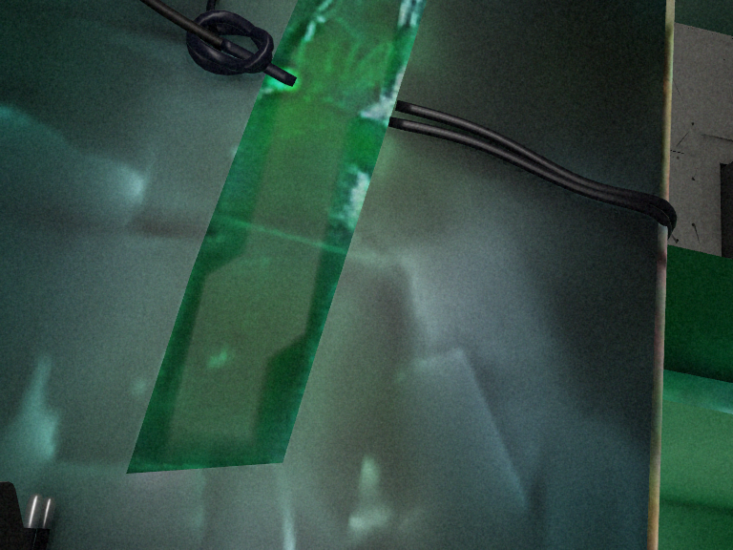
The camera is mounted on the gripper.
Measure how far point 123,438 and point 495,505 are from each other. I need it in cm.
12.4 centimetres
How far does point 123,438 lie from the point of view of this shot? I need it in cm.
25.3 centimetres
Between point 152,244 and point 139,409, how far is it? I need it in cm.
5.6 centimetres
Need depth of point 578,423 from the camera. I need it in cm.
28.2 centimetres
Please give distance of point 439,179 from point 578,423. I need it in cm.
10.2 centimetres
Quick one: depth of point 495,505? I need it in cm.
26.7 centimetres
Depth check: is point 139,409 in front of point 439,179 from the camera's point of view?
Yes
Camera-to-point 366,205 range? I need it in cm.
29.3 centimetres
